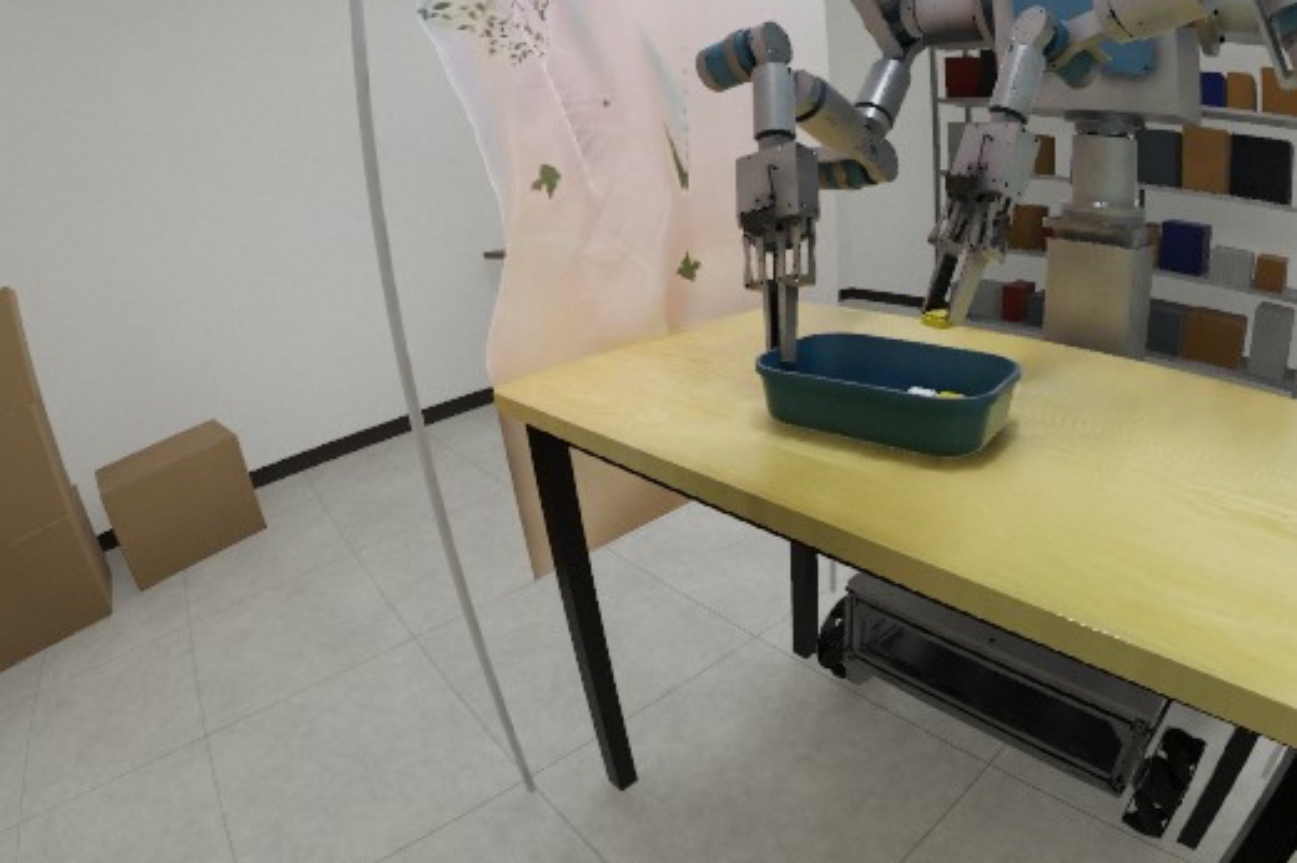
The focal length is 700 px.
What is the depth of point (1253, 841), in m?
0.34
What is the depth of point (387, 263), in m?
0.76
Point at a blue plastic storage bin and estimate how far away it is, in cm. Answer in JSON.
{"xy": [844, 372], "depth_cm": 76.0}
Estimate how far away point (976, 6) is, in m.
0.82
